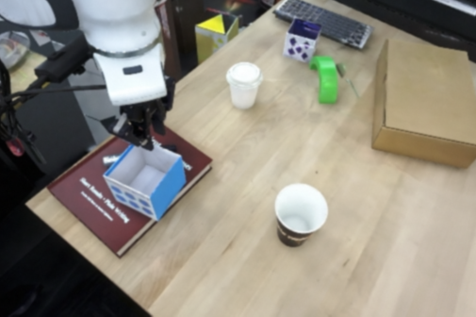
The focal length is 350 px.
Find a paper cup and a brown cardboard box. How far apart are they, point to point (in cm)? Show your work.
Paper cup: pixel (297, 208), depth ≈ 66.2 cm
Brown cardboard box: pixel (424, 96), depth ≈ 80.1 cm
Offset in the image plane ≈ 38.0 cm
Depth offset = 80.1 - 66.2 = 13.9 cm
Total distance = √(offset in the image plane² + depth offset²) = √(38.0² + 13.9²) = 40.5 cm
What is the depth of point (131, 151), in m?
0.616
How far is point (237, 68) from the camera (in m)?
0.801
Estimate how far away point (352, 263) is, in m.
0.636
